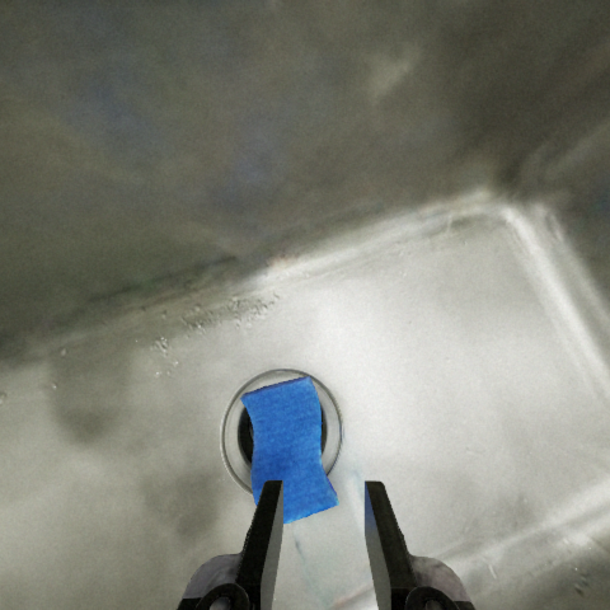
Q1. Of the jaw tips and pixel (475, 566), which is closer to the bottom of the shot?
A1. pixel (475, 566)

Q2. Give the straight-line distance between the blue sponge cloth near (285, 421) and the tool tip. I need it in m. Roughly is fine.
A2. 0.14 m

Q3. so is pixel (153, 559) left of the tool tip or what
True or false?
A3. true

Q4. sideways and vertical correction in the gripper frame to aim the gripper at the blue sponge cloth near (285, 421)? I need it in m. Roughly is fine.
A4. 0.03 m left; 0.03 m down

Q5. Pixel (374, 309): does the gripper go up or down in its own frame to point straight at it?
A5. up

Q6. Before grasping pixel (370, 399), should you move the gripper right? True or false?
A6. true

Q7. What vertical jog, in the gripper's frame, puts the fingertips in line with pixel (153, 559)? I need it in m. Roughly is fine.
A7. 0.14 m down

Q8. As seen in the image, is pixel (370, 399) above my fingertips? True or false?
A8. true

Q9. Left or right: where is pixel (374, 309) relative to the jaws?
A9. right

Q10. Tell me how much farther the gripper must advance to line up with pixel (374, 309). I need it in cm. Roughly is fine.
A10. 17 cm

